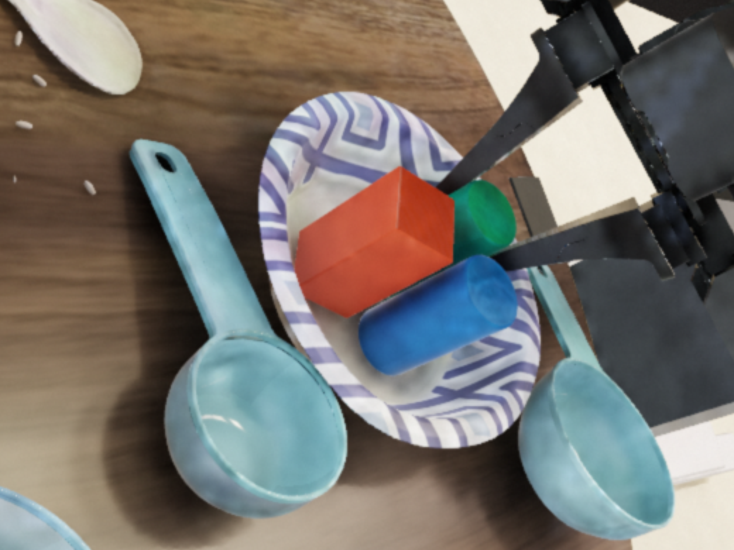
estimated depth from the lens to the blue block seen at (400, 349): 376 millimetres
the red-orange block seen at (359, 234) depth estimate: 352 millimetres
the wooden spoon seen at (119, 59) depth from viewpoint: 363 millimetres
